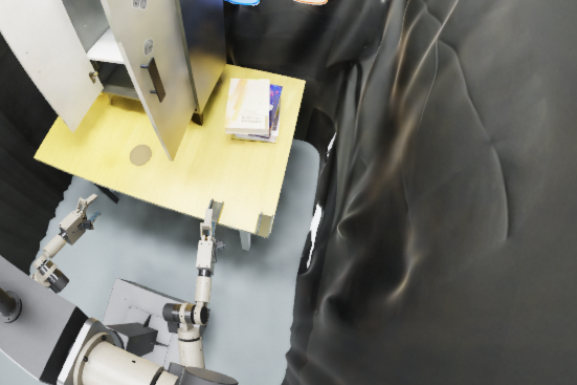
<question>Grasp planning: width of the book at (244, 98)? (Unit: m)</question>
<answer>Maybe 0.161 m.</answer>
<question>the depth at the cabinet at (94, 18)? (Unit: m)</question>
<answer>It's about 0.915 m away.</answer>
